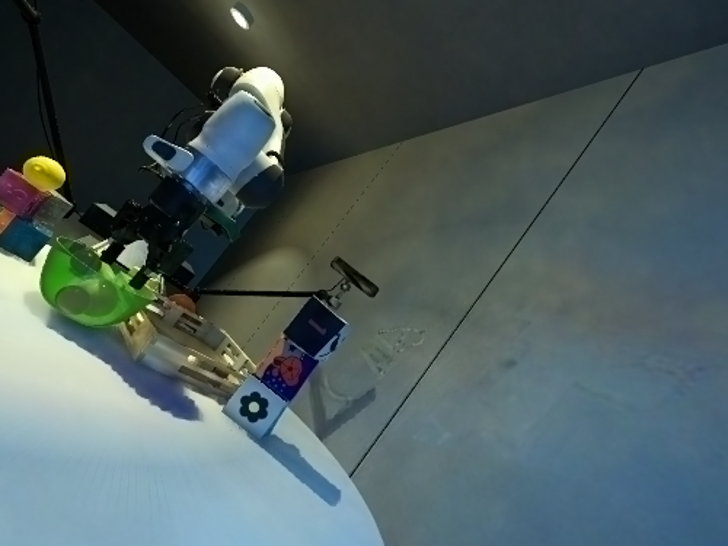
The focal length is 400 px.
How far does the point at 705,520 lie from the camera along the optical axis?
60.4cm

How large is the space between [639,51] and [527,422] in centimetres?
129.9

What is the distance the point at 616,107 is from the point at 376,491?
145.2 centimetres

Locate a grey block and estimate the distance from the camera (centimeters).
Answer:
[58, 210], 71.4 centimeters

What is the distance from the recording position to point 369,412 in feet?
4.178

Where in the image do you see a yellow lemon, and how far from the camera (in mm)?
(42, 178), 615 mm

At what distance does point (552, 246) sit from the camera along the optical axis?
1.197 meters

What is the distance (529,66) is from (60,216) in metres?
1.741

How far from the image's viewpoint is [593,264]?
105.8 centimetres

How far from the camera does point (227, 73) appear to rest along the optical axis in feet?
3.219

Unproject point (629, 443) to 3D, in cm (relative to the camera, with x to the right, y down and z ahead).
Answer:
(49.2, 32.0, 73.7)

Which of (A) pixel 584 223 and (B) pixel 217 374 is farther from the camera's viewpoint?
(A) pixel 584 223

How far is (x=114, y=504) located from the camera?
280 mm

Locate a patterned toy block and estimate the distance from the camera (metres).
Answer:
[284,360], 0.627 metres

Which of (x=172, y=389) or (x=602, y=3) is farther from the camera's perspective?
(x=602, y=3)

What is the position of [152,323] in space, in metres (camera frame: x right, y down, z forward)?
(-0.326, 0.080, 0.587)

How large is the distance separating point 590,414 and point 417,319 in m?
0.672

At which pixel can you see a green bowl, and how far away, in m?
[79,275], 0.504 m

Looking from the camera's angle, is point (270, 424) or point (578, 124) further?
point (578, 124)

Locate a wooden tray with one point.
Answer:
[168, 354]

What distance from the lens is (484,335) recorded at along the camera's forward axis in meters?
1.152

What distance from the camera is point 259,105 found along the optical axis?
634mm
